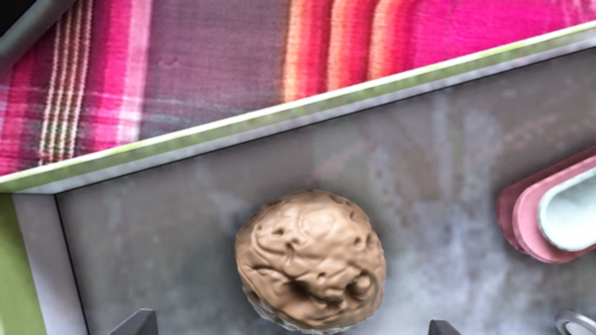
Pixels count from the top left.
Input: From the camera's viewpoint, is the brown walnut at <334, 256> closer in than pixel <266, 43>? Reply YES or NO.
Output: YES.
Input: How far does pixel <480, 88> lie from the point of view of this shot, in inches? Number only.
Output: 5.5
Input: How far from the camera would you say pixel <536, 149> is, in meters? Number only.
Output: 0.138
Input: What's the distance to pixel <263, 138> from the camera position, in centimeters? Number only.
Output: 14.0
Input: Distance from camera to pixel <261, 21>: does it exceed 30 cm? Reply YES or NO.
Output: NO.
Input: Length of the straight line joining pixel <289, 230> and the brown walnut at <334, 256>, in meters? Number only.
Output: 0.010
